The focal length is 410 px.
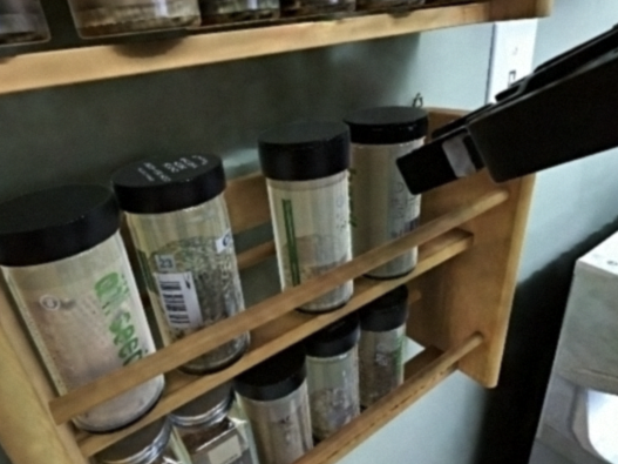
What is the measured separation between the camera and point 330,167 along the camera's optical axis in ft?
0.68

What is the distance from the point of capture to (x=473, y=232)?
0.33m

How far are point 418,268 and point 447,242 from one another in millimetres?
39

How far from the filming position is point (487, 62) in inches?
15.07

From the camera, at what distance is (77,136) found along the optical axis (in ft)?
0.65

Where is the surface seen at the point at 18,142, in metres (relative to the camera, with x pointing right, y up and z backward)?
(-0.135, 0.041, -0.182)

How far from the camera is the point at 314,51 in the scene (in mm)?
267

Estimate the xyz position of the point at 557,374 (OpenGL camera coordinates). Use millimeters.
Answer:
(300, -173, -517)

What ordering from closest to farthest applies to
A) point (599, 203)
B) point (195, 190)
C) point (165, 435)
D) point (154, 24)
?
1. point (154, 24)
2. point (195, 190)
3. point (165, 435)
4. point (599, 203)

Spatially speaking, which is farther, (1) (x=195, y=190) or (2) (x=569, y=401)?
(2) (x=569, y=401)

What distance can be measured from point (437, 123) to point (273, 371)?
21.9cm

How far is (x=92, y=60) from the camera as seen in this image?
0.456 feet

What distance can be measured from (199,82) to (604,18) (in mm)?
494

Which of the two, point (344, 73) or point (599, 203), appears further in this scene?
point (599, 203)

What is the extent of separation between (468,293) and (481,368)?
0.07m

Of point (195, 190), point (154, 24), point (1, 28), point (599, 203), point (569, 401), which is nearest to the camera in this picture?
point (1, 28)

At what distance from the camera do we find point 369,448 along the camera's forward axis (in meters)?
0.47

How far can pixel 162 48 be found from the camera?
15.2 centimetres

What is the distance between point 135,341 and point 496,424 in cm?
72.2

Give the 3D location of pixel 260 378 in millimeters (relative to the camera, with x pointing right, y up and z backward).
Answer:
(-29, -86, -237)

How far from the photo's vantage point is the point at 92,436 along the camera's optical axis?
7.04 inches

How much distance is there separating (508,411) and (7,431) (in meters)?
0.78

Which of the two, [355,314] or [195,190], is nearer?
[195,190]
